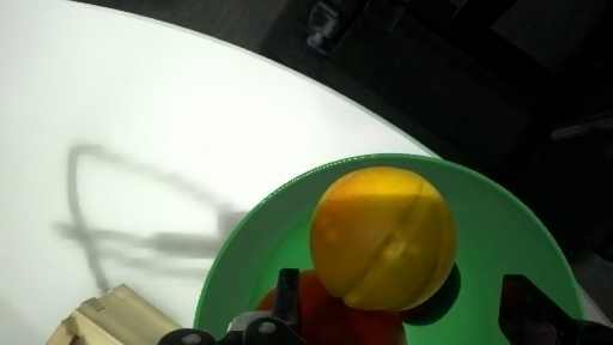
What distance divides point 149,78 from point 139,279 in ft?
0.381

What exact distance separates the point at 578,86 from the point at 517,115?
157 millimetres

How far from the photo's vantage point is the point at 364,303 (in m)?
0.164

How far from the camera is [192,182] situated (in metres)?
0.252

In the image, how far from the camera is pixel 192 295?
24.9 centimetres

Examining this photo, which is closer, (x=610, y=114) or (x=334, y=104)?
(x=334, y=104)

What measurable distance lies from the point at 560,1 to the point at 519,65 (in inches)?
10.69

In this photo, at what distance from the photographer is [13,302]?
249 millimetres

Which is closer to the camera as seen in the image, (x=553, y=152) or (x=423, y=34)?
(x=553, y=152)

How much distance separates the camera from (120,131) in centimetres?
25.3

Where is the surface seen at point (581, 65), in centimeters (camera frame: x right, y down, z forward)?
(63.3, -24.7, 100.9)

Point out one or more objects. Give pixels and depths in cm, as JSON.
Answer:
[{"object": "yellow fruit", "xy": [382, 227], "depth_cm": 15.8}]

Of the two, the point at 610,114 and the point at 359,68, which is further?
the point at 359,68

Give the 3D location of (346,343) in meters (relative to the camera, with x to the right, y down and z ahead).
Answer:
(0.015, 0.064, 0.164)

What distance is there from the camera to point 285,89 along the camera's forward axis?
10.04 inches

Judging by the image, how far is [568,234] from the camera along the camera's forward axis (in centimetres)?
99.1

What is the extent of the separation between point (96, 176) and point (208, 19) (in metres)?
0.842

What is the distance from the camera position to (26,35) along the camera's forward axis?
0.839ft
